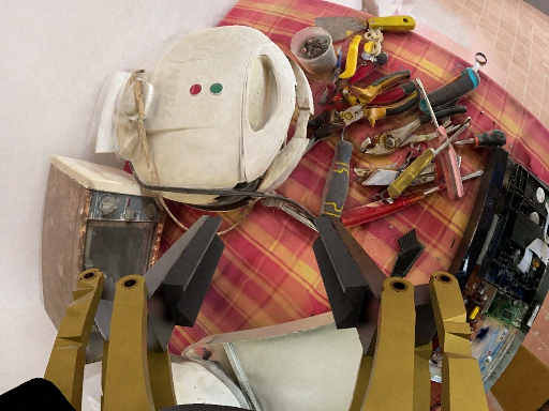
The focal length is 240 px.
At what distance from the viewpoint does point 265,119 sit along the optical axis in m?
0.32

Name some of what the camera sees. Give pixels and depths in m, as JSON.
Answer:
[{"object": "black disc drive", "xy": [529, 244], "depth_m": 0.202}, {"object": "white sandwich maker", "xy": [193, 124], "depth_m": 0.291}]

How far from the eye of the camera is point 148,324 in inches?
2.36

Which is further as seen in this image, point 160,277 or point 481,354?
point 481,354

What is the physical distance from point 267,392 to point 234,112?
36.9 centimetres

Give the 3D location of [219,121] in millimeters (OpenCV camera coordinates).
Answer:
(-71, -108, 287)

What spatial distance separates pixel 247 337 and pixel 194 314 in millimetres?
178

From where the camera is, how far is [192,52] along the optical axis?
0.30 m

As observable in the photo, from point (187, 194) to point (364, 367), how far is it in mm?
303

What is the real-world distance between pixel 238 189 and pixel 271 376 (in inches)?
9.96

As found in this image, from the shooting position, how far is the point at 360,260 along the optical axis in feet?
0.28

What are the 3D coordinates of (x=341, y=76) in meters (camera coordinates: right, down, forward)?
(0.108, -0.208, 0.335)

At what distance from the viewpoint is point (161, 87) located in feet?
0.99

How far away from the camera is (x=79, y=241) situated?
0.27 m

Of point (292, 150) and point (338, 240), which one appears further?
point (292, 150)

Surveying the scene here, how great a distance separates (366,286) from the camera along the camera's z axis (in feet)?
0.23

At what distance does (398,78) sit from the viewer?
0.993ft

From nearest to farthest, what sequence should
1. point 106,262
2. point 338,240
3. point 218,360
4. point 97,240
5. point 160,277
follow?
point 160,277 → point 338,240 → point 218,360 → point 97,240 → point 106,262
